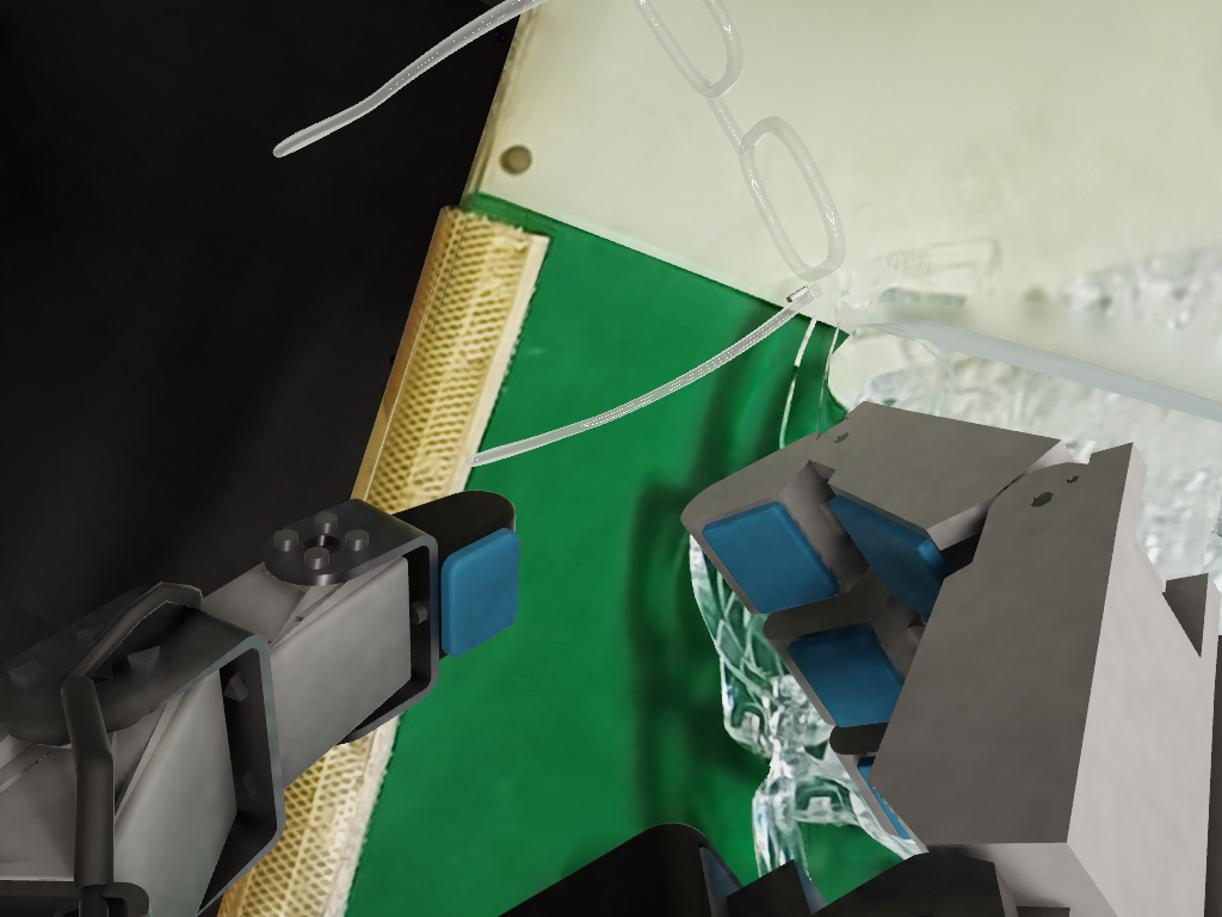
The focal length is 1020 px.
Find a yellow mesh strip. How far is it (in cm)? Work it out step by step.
Location: (503, 289)
Endpoints: (397, 350), (510, 385)
Size in pixels = √((510 - 397)² + (385 - 350)²) = 118 px
Physical size ≈ 4.1 cm
Distance from the camera = focal length × physical size / size in pixels = 1020 × 4.1 / 118 = 35.4 cm
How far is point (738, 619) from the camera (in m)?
0.324
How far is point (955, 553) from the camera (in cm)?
14.9
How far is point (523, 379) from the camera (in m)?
0.353
